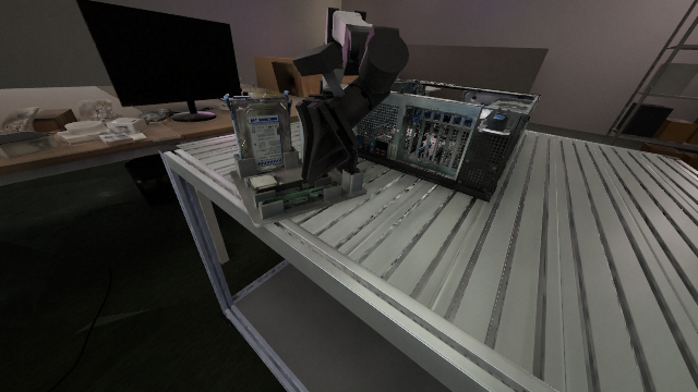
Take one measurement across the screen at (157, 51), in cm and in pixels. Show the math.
Actual size ≈ 36.3 cm
Endpoints: (149, 104), (164, 13)
Size in pixels = √((164 - 149)² + (104 - 13)²) = 92 px
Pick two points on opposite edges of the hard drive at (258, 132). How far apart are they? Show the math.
Actual size ≈ 14.7 cm
Endpoints: (257, 98), (261, 171)
Size in pixels = √((261 - 257)² + (171 - 98)²) = 73 px
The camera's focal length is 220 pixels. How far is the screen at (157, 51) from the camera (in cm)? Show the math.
Distance = focal length × actual size / size in pixels = 220 × 36.3 / 92 = 86.8 cm
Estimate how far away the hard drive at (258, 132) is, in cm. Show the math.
Distance = focal length × actual size / size in pixels = 220 × 14.7 / 73 = 44.3 cm
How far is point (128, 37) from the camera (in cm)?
83.7
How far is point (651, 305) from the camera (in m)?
0.272
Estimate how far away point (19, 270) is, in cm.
118.5
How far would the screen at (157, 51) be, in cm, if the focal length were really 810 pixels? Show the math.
Distance = focal length × actual size / size in pixels = 810 × 36.3 / 92 = 319.6 cm
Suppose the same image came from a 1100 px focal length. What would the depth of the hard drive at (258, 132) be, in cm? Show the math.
Distance = focal length × actual size / size in pixels = 1100 × 14.7 / 73 = 221.5 cm
